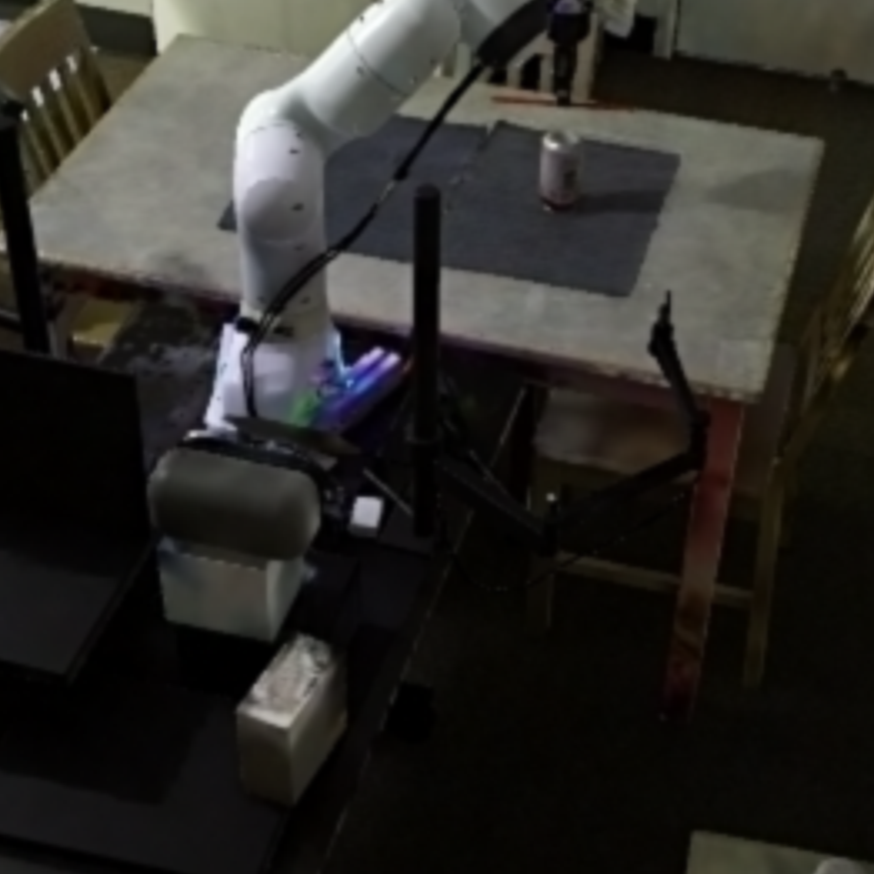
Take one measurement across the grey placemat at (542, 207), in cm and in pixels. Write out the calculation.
Real span ≈ 33.3 cm
Edges: (457, 191), (656, 229)
Apparent span = √((656 − 457)² + (229 − 191)²) = 203 px
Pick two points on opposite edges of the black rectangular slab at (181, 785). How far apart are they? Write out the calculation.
Real span ≈ 33.9 cm
Edges: (0, 746), (289, 809)
Apparent span = √((289 − 0)² + (809 − 746)²) = 296 px
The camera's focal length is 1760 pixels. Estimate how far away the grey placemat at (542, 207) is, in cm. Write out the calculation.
Depth = focal length × real span / apparent span = 1760 × 33.3 / 203 = 288.7 cm
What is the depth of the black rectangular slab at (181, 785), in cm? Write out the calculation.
Depth = focal length × real span / apparent span = 1760 × 33.9 / 296 = 201.6 cm
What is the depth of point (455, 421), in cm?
247.6
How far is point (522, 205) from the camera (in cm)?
286.4
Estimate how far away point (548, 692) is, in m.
3.086
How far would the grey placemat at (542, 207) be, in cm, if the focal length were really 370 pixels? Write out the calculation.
Depth = focal length × real span / apparent span = 370 × 33.3 / 203 = 60.7 cm
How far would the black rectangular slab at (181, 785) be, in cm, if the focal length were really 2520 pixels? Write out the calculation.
Depth = focal length × real span / apparent span = 2520 × 33.9 / 296 = 288.6 cm
